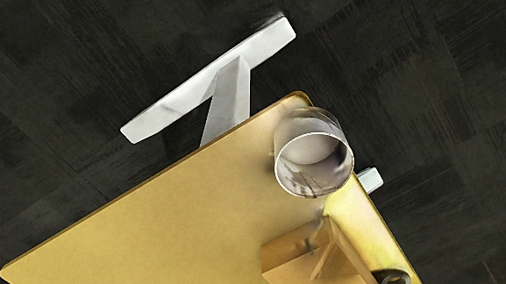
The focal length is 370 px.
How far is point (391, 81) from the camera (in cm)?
113.7
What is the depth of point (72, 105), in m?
1.18
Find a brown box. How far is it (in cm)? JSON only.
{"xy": [310, 249], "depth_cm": 53.4}
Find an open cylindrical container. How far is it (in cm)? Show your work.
Pixel: (319, 135)
Opposite edges: (312, 107), (315, 198)
Span in the image = √((315 - 312)² + (198 - 107)²) = 91 px
True span ≈ 11.4 cm
Distance from the camera = focal length × true span / span in the image = 370 × 11.4 / 91 = 46.4 cm
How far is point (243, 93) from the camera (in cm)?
83.1
